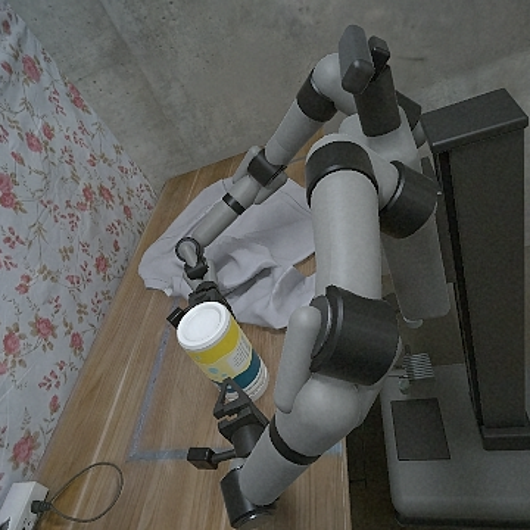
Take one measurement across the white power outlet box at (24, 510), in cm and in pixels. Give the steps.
Physical size ~ 8.0 cm
Edges: (4, 500), (36, 516)
Size in the image = sqrt((36 - 4)**2 + (516 - 500)**2) = 36 px
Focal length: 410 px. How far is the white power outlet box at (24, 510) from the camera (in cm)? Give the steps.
Distance from the camera = focal length * physical size / size in the image = 410 * 8.0 / 36 = 91.1 cm
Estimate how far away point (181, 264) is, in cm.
125.1
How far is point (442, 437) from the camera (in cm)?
127.6
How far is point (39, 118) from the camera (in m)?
1.300
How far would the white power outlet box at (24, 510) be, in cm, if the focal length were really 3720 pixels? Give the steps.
Distance from the camera = focal length * physical size / size in the image = 3720 * 8.0 / 36 = 826.7 cm
